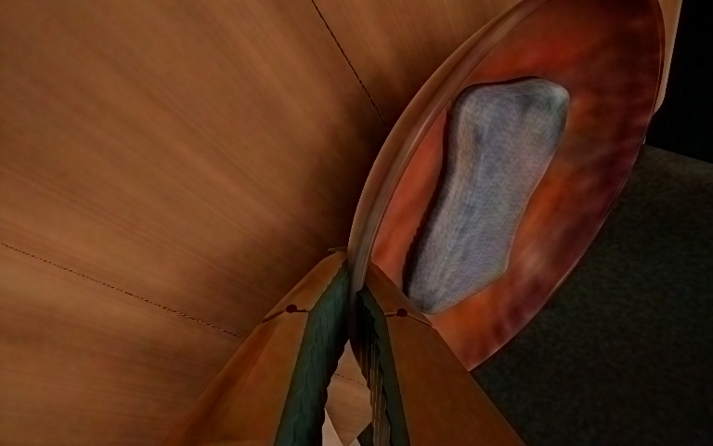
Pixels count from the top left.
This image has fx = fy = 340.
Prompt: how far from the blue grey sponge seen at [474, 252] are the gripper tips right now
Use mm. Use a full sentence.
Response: From the fingertips, the distance to the blue grey sponge comes to 75 mm.

